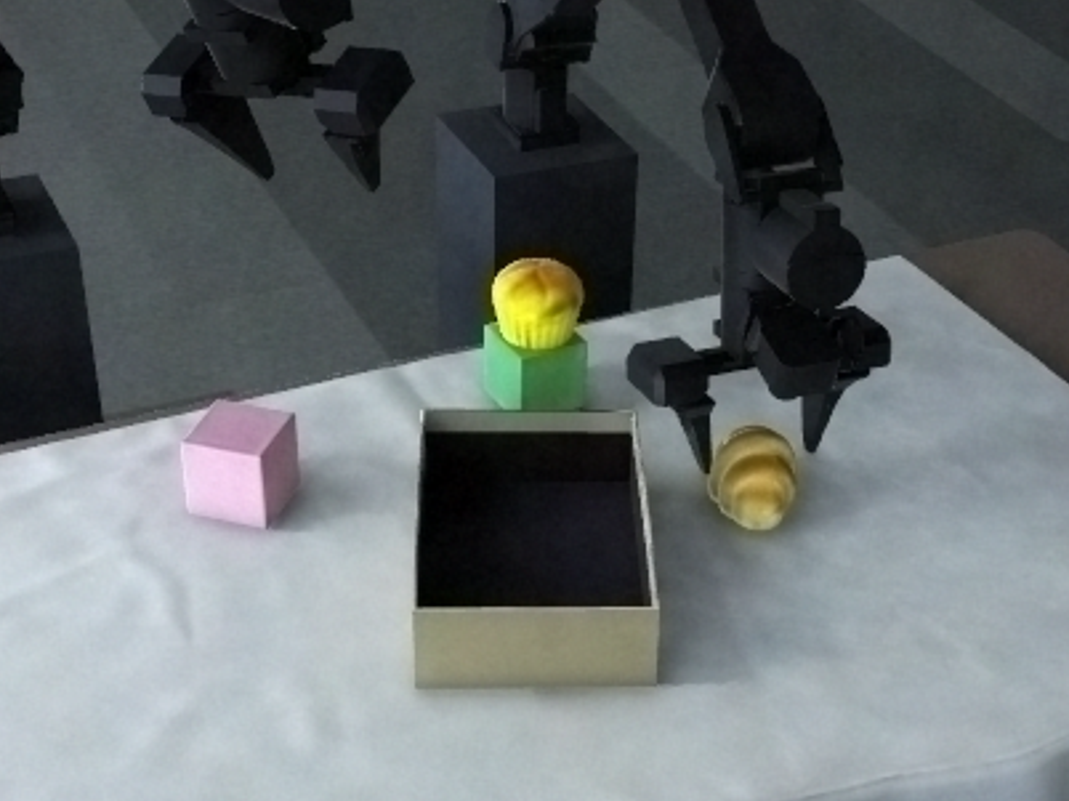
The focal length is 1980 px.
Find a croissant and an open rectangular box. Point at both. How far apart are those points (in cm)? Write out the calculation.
Croissant: at (764, 456), depth ≈ 144.0 cm
Open rectangular box: at (570, 557), depth ≈ 140.5 cm
Difference across the image ≈ 15.8 cm
Depth difference = 144.0 − 140.5 = 3.5 cm
Straight-line distance = √(difference across the image² + depth difference²) = √(15.8² + 3.5²) = 16.2 cm
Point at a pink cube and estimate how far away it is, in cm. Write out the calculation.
Location: (232, 456)
Edges: (181, 451), (299, 475)
Size in pixels = √((299 − 181)² + (475 − 451)²) = 120 px
Actual size ≈ 9.1 cm
Distance = focal length × actual size ÷ size in pixels = 1980 × 9.1 ÷ 120 = 150.2 cm
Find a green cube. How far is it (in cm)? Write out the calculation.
Location: (559, 389)
Edges: (484, 365), (587, 365)
Size in pixels = 587 − 484 = 103 px
Actual size ≈ 8.2 cm
Distance = focal length × actual size ÷ size in pixels = 1980 × 8.2 ÷ 103 = 157.6 cm
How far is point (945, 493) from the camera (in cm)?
150.4
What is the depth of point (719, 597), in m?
1.385
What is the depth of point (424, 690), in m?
1.286
